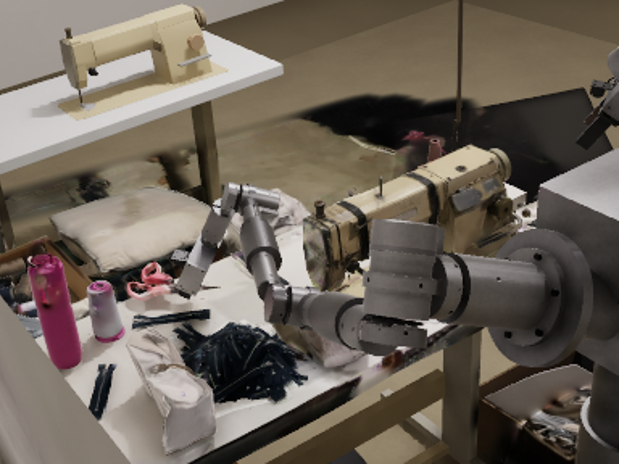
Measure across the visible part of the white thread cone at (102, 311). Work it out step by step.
Actual span ≈ 12.8 cm
Opposite edges: (94, 282), (112, 341)
Span in pixels = √((112 - 94)² + (341 - 282)²) = 62 px
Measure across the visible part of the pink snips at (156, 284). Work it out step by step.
Actual span ≈ 8.1 cm
Opposite edges: (140, 301), (167, 274)
Span in pixels = √((167 - 140)² + (301 - 274)²) = 38 px
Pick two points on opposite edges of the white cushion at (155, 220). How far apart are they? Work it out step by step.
Actual span ≈ 42.6 cm
Opposite edges: (69, 249), (204, 204)
Span in pixels = √((204 - 69)² + (249 - 204)²) = 142 px
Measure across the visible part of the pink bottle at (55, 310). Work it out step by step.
Actual span ≈ 6.4 cm
Opposite edges: (38, 315), (72, 307)
Span in pixels = √((72 - 38)² + (315 - 307)²) = 35 px
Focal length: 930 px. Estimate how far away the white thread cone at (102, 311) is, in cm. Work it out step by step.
Distance = focal length × actual span / span in pixels = 930 × 12.8 / 62 = 192.0 cm
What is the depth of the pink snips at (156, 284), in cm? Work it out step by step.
Distance = focal length × actual span / span in pixels = 930 × 8.1 / 38 = 198.2 cm
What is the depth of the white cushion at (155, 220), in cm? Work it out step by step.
Distance = focal length × actual span / span in pixels = 930 × 42.6 / 142 = 279.0 cm
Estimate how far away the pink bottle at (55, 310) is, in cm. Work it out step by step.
Distance = focal length × actual span / span in pixels = 930 × 6.4 / 35 = 170.1 cm
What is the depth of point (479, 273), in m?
1.049
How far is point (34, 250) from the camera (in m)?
2.621
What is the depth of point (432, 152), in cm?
224.8
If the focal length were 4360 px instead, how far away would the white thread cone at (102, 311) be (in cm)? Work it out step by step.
Distance = focal length × actual span / span in pixels = 4360 × 12.8 / 62 = 900.1 cm
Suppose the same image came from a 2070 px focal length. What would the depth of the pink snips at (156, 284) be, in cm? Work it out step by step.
Distance = focal length × actual span / span in pixels = 2070 × 8.1 / 38 = 441.2 cm
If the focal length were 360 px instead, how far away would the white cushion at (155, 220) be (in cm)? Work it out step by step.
Distance = focal length × actual span / span in pixels = 360 × 42.6 / 142 = 108.0 cm
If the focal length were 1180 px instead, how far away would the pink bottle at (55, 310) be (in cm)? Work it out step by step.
Distance = focal length × actual span / span in pixels = 1180 × 6.4 / 35 = 215.8 cm
